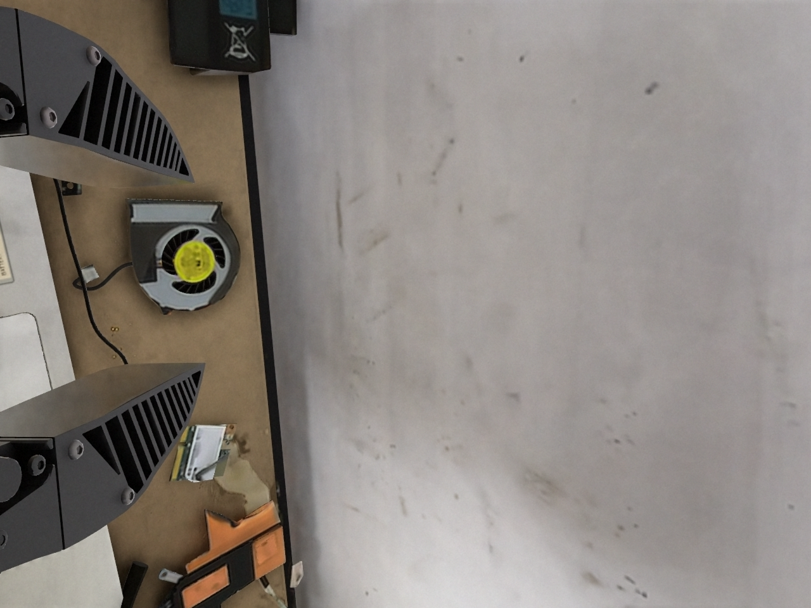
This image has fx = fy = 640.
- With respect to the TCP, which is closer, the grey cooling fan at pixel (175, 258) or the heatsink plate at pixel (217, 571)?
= grey cooling fan
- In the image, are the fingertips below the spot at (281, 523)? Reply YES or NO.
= NO
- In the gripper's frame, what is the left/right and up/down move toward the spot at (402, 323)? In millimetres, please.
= right 52, then down 25
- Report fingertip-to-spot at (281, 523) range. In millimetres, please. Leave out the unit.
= 200
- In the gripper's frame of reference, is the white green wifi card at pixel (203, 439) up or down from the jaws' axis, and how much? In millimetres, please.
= down 82
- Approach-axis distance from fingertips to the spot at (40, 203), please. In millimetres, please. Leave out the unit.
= 51
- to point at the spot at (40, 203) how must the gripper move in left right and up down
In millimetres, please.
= left 79, then up 24
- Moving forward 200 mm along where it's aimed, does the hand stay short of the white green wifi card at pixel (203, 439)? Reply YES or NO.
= NO
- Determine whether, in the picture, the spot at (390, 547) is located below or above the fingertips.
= below
